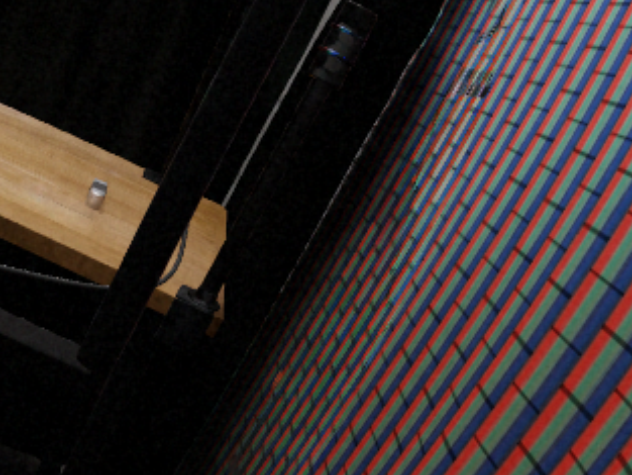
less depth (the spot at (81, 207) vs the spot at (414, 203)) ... The spot at (414, 203).
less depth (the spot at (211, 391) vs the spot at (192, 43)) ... The spot at (211, 391).
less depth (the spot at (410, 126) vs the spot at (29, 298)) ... The spot at (410, 126).
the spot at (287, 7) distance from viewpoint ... 20.2 inches.
